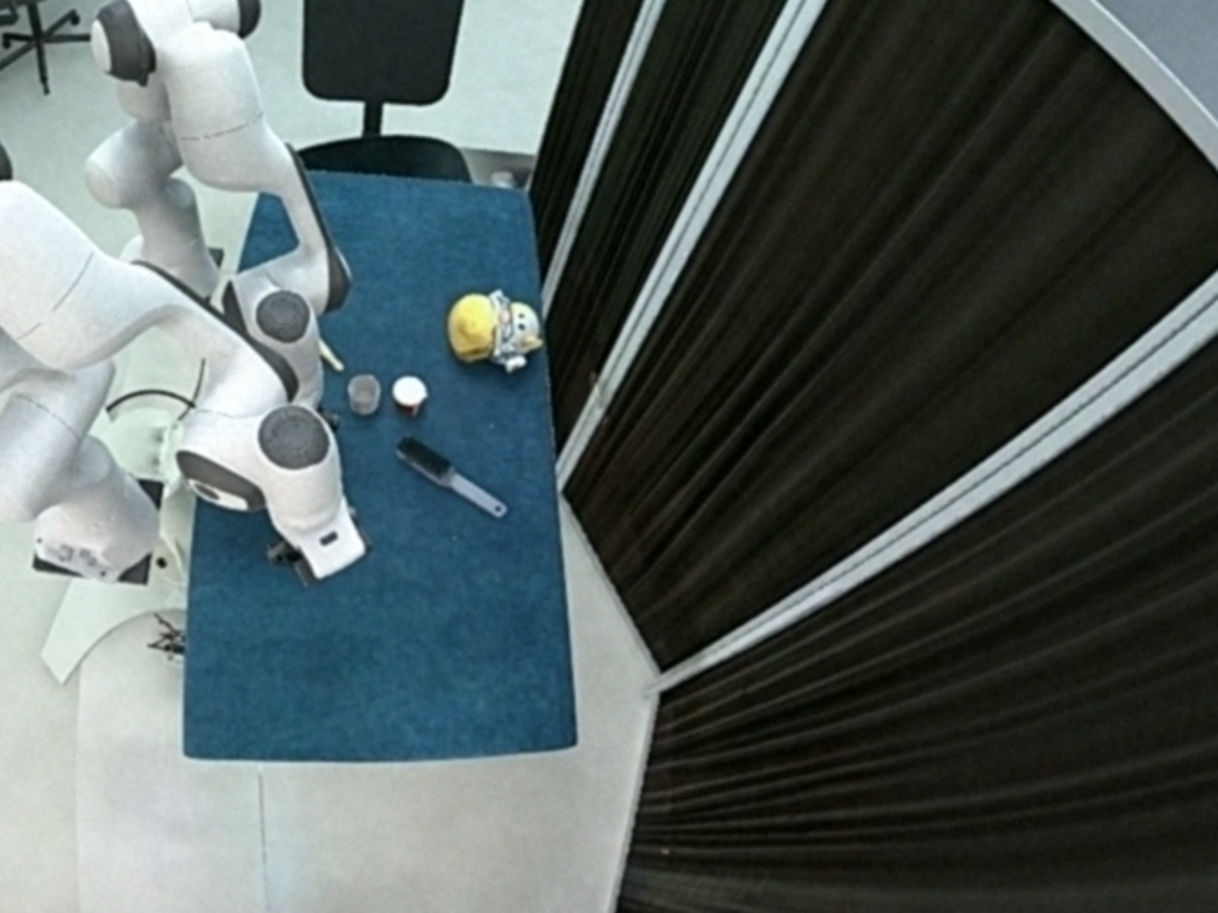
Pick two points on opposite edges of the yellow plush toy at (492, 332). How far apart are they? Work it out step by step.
Actual size ≈ 16.1 cm
Edge pixels: (450, 340), (538, 325)
Size in pixels = √((538 − 450)² + (340 − 325)²) = 89 px
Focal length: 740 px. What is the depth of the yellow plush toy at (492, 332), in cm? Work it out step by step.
Distance from the camera = focal length × actual size / size in pixels = 740 × 16.1 / 89 = 133.9 cm
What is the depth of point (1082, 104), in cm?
57.2
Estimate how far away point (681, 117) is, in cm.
122.1
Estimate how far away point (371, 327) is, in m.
1.319
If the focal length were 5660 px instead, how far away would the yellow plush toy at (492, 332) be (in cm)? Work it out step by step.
Distance from the camera = focal length × actual size / size in pixels = 5660 × 16.1 / 89 = 1023.9 cm
